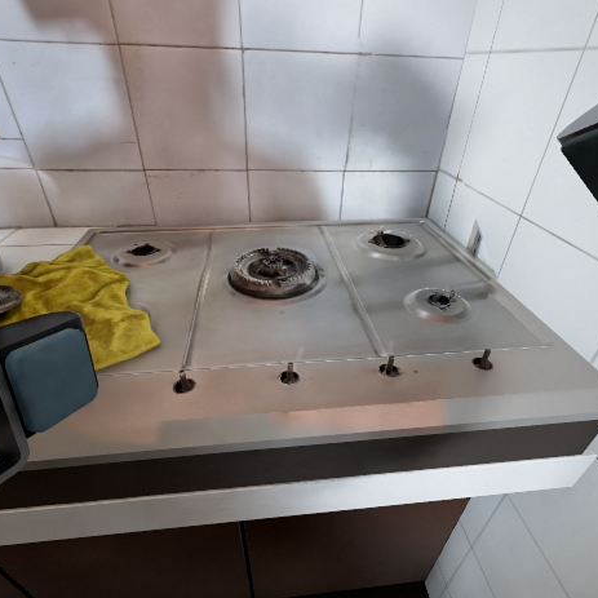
Question: Depth of pixel column 344, row 328 from the viewer in cm?
Answer: 48.0 cm

Question: Depth of pixel column 181, row 422 from the viewer in cm?
Answer: 34.0 cm

Question: Depth of pixel column 159, row 537 from the viewer in cm?
Answer: 62.7 cm

Question: Depth of pixel column 525, row 93 from the viewer in cm?
Answer: 53.3 cm

Question: Depth of pixel column 588, row 91 from the viewer in cm?
Answer: 43.4 cm

Question: Depth of pixel column 488, row 465 from the viewer in cm?
Answer: 41.6 cm

Question: distance camera pixel column 399, row 541
Answer in cm.
Answer: 74.5 cm

